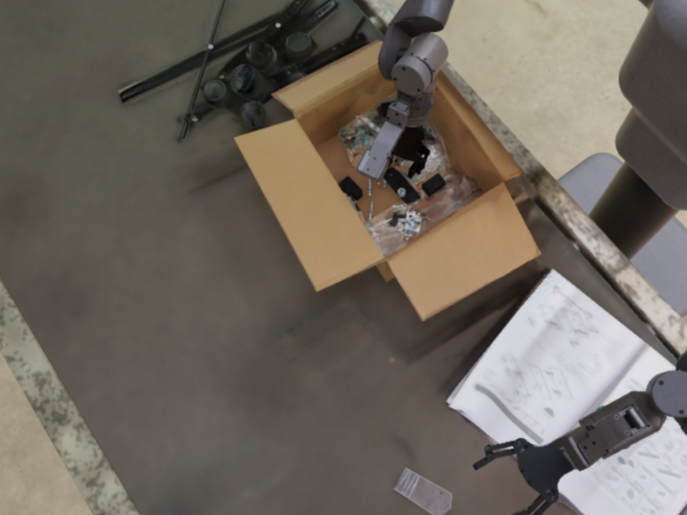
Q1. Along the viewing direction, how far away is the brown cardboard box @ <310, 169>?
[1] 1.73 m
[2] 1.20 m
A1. 2

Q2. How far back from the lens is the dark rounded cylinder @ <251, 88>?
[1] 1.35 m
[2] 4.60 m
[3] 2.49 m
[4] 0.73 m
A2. 1

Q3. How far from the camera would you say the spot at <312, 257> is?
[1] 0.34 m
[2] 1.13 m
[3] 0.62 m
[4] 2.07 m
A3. 2

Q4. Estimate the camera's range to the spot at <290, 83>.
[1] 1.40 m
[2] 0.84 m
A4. 1

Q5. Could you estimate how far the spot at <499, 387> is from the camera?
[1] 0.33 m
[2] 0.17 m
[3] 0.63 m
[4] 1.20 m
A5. 4

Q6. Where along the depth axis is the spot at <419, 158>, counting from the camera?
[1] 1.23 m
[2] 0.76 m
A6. 1

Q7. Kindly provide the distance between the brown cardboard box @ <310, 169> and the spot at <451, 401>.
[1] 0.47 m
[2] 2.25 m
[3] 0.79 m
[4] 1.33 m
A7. 1

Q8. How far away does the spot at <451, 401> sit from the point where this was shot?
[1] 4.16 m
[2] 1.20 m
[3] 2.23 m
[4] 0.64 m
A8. 2

